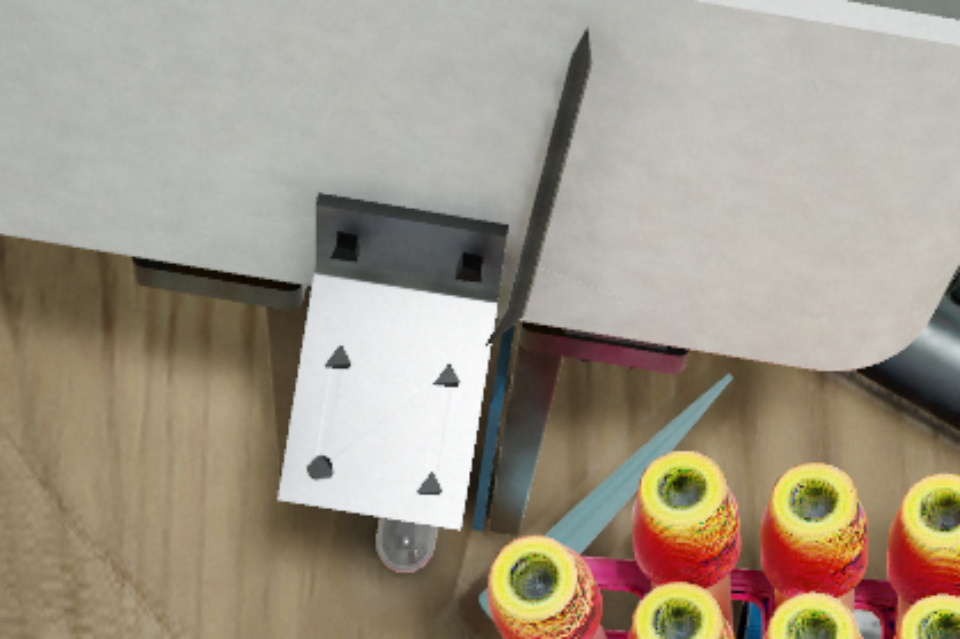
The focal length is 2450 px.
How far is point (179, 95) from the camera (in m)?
0.326
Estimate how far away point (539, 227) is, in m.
0.328
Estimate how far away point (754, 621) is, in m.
0.459
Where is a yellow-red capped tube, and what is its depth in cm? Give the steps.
Location: (821, 518)
Edges: (761, 538), (867, 538)
Apparent span = 867 − 761 = 106 px
Actual span ≈ 1.6 cm
Depth = focal length × actual span / apparent span = 2450 × 1.6 / 106 = 37.0 cm
